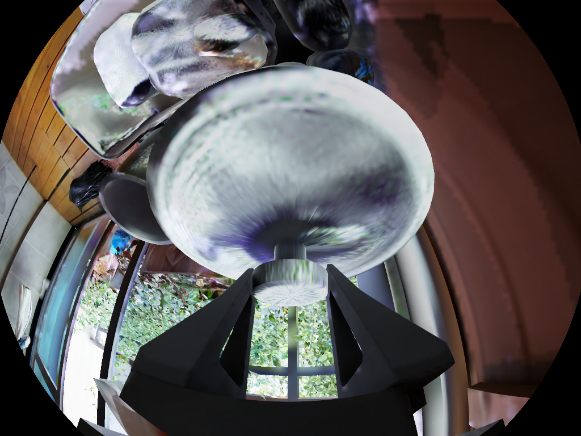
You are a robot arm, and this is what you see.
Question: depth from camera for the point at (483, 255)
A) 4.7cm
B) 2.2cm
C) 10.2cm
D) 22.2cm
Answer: C

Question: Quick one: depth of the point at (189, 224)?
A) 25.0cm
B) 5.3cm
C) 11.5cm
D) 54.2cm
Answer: C

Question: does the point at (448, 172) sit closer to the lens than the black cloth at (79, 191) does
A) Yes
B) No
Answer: A

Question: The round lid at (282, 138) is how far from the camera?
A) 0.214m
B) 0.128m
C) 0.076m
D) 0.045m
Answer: C

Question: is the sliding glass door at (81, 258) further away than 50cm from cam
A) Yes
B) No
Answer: A

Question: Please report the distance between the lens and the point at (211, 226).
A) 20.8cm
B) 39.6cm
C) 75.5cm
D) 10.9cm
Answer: D

